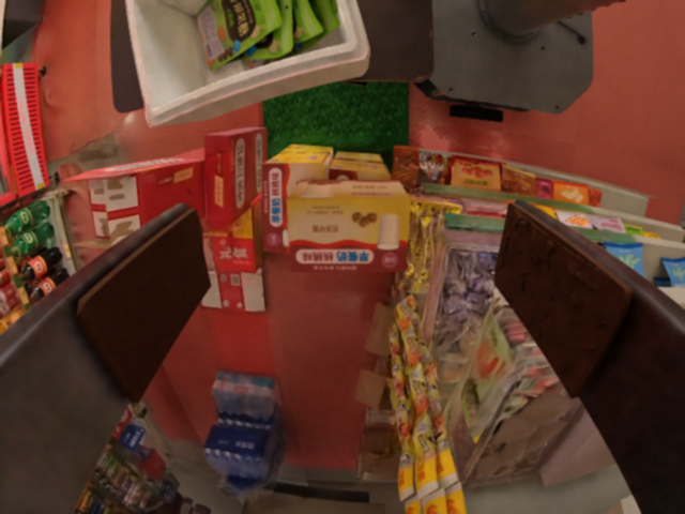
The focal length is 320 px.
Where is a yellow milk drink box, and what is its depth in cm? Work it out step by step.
Position in the image: (366, 238)
Endpoints: (288, 225), (408, 225)
Apparent size = 408 − 288 = 120 px
Real size ≈ 26.6 cm
Distance from the camera = focal length × real size / apparent size = 320 × 26.6 / 120 = 70.9 cm
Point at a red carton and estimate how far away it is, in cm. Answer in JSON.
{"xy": [222, 180], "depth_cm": 85.4}
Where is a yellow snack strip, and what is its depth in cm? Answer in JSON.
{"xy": [399, 379], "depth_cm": 67.1}
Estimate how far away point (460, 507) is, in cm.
30.4
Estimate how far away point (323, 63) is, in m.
0.293
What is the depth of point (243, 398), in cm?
158.0
